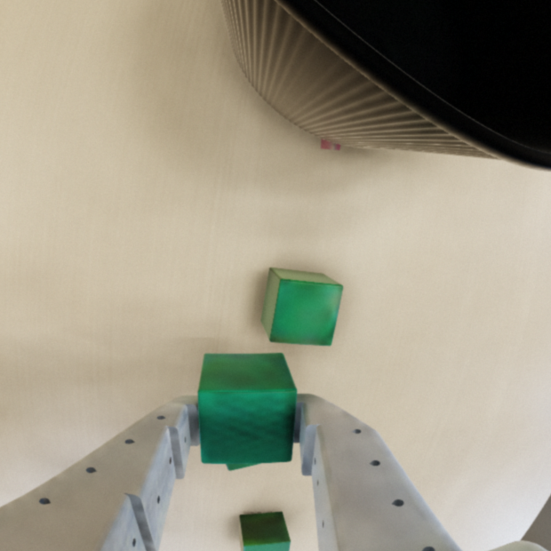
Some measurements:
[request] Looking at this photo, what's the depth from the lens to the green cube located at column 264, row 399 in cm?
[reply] 7.1 cm
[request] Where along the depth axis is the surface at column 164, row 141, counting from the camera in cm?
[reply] 11.0 cm
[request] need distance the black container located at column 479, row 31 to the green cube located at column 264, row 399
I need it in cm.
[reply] 15.0 cm
